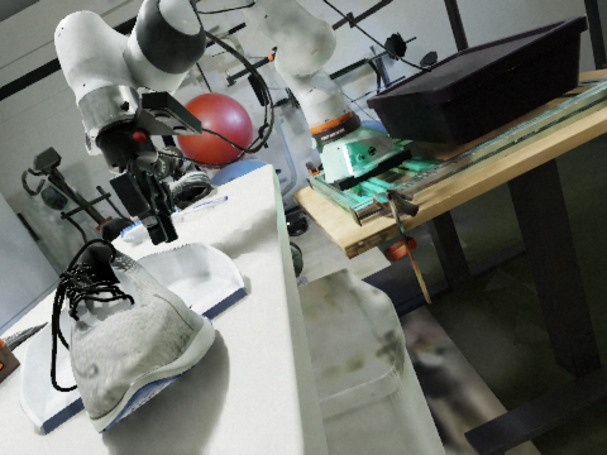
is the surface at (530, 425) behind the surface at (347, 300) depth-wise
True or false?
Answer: True
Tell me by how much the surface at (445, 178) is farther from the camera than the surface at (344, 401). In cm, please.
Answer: Roughly 25.3 cm
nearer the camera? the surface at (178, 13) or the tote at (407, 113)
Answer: The surface at (178, 13)
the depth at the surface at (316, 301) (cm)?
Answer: Roughly 82.2 cm
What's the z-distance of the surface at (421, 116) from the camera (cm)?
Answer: Roughly 98.8 cm
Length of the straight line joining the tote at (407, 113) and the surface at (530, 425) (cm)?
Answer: Roughly 85.7 cm
